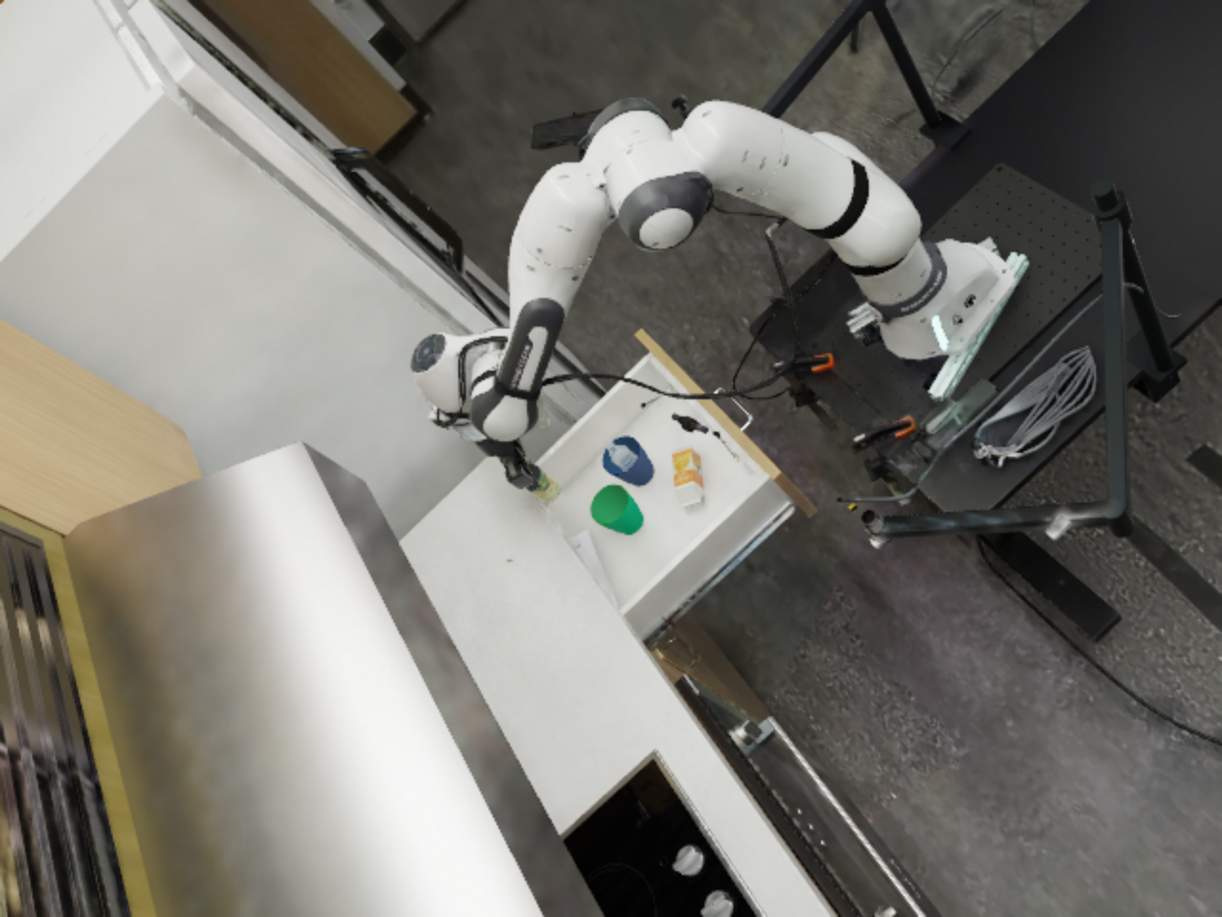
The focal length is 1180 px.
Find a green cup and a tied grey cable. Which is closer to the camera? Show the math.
Green cup: pixel (613, 501), depth: about 212.5 cm
Tied grey cable: pixel (1049, 386), depth: about 177.8 cm
Compare the depths: 177.8 < 212.5
Closer to the camera: tied grey cable
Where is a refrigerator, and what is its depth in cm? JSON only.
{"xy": [189, 86], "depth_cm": 160.5}
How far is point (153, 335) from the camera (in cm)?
178.8
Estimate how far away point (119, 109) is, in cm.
163.7
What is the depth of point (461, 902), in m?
0.939
